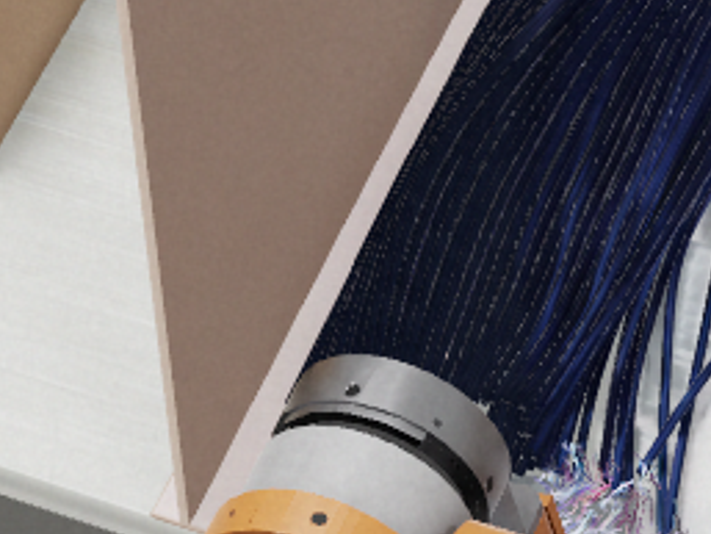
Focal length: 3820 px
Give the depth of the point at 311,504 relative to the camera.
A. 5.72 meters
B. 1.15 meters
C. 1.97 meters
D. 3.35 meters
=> B.
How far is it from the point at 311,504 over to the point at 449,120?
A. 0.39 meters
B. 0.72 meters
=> B.
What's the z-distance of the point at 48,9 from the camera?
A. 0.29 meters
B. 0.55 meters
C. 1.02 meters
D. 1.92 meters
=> D.
